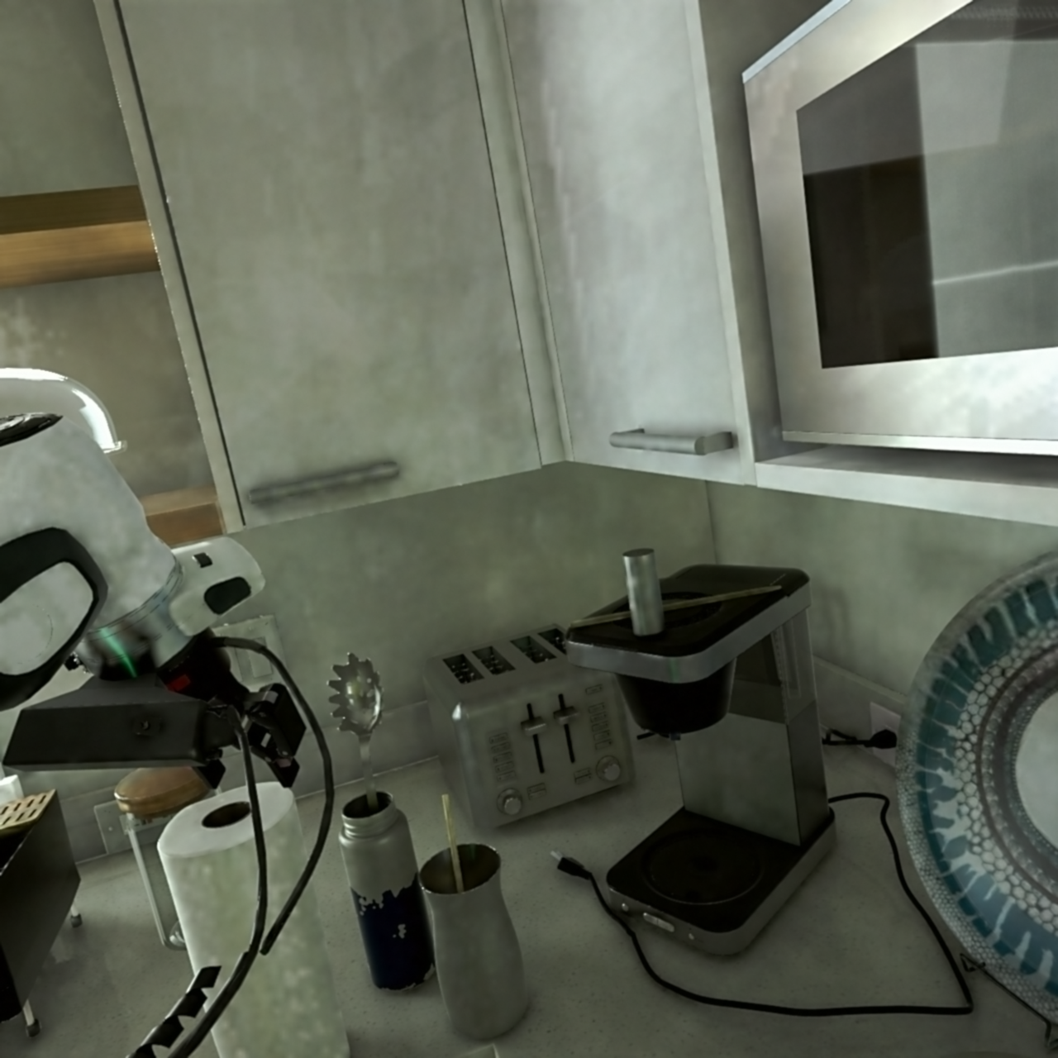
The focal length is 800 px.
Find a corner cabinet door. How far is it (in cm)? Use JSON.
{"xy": [362, 350], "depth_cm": 95.0}
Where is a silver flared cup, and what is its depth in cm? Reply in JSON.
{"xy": [474, 917], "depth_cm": 74.6}
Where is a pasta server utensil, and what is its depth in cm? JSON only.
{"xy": [345, 677], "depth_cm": 90.8}
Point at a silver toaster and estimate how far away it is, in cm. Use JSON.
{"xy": [484, 713], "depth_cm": 108.0}
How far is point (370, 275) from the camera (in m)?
0.942
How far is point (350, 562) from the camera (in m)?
1.300
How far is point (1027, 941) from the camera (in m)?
0.725
